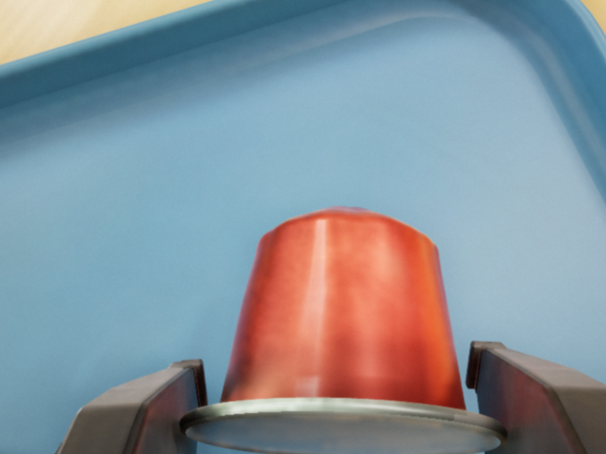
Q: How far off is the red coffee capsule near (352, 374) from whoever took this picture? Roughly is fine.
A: around 3 inches
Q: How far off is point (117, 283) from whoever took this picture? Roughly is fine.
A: around 6 inches
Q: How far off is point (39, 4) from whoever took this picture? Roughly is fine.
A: around 7 inches
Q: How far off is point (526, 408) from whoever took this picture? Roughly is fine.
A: around 3 inches
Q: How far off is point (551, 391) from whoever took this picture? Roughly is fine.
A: around 3 inches
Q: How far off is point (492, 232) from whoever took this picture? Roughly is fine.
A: around 6 inches
